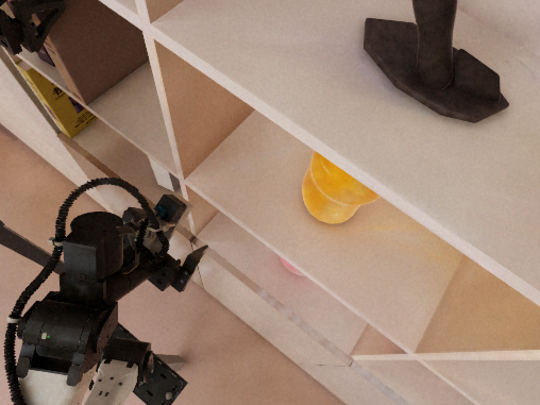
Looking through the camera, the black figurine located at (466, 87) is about 14.2 inches away.
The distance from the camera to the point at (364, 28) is 15.7 inches.
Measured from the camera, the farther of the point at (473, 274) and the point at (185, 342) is the point at (185, 342).
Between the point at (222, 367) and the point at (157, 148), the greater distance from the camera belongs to the point at (222, 367).
